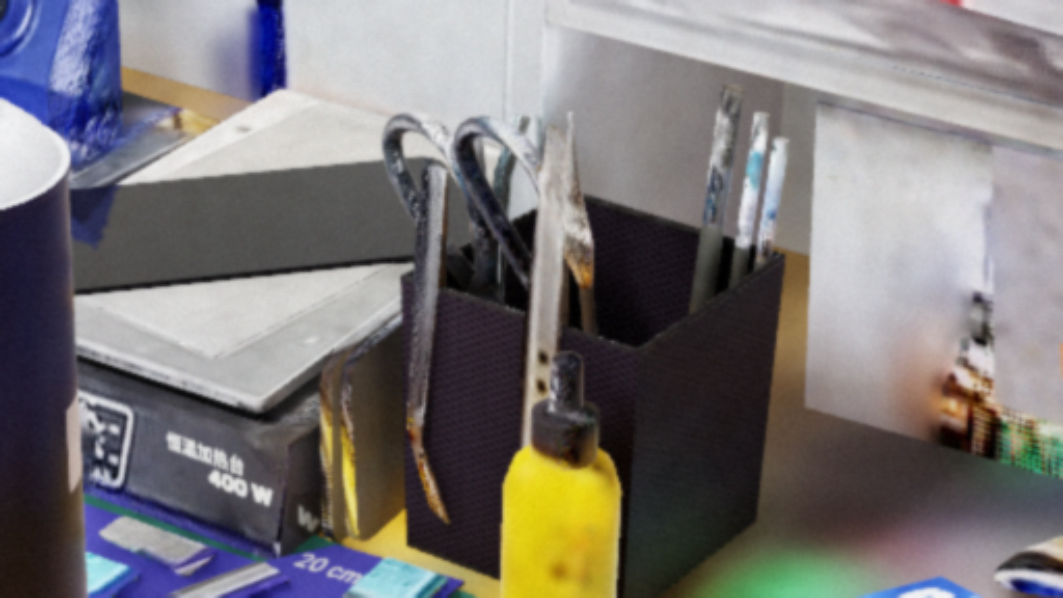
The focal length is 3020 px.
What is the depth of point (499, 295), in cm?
94.7
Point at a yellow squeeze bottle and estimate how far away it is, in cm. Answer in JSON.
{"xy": [540, 530], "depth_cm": 88.3}
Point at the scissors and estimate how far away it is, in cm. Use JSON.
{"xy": [491, 223], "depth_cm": 90.6}
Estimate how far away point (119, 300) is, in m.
0.999
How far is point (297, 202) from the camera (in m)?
1.061
